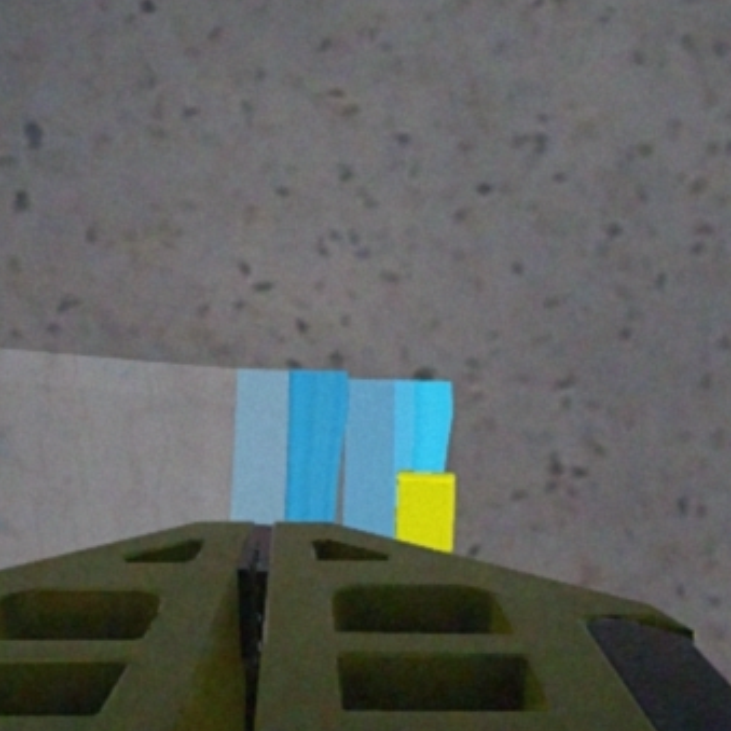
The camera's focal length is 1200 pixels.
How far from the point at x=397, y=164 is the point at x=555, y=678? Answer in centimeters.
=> 15.5 cm
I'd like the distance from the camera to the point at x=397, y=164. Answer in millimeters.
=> 209 mm
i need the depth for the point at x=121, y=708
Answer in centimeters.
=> 6.0 cm
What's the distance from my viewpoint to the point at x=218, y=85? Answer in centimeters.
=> 21.0 cm
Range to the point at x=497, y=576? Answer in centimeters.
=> 8.2 cm
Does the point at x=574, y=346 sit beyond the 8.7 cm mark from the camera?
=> yes
